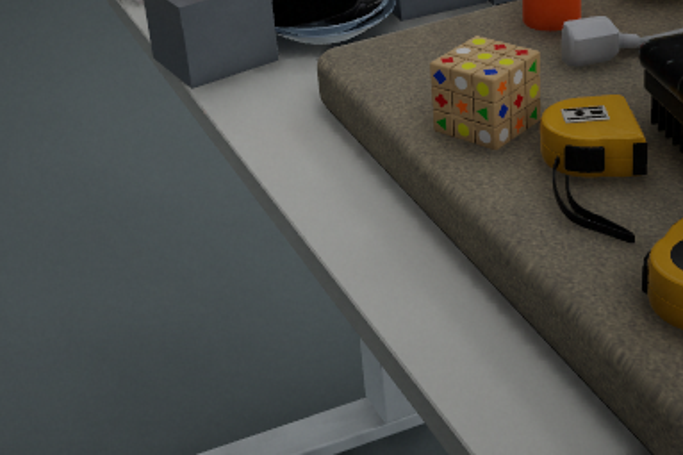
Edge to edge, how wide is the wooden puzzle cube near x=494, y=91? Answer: 7.7 centimetres
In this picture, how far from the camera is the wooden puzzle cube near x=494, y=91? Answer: 86.3 centimetres
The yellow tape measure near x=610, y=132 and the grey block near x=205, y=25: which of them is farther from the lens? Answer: the grey block
